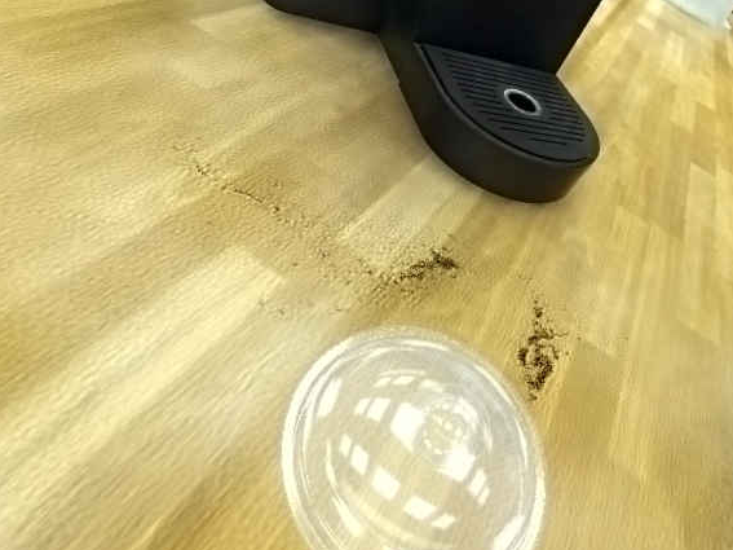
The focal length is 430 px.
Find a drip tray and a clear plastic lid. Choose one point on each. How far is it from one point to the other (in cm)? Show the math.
Drip tray: at (464, 157), depth ≈ 24.5 cm
Clear plastic lid: at (458, 497), depth ≈ 12.3 cm
Gap in the image plane ≈ 14.2 cm
Depth gap = 24.5 − 12.3 = 12.2 cm
Straight-line distance = √(gap in the image plane² + depth gap²) = √(14.2² + 12.2²) = 18.7 cm
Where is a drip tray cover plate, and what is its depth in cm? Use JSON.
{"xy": [564, 117], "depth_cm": 27.6}
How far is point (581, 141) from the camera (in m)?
0.264
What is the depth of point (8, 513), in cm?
10.7
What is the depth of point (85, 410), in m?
0.125
